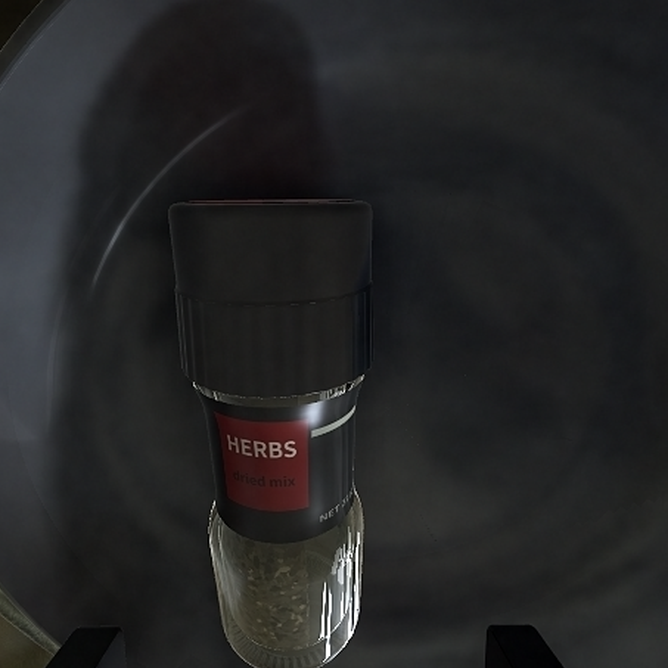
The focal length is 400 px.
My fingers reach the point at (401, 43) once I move 0.02 m to the right, 0.11 m up and 0.02 m forward.
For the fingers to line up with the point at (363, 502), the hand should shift 0.02 m to the right.
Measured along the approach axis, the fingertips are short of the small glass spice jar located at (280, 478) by 0.02 m.
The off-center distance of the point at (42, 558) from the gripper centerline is 0.07 m to the left.
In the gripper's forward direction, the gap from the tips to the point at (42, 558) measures 0.03 m.
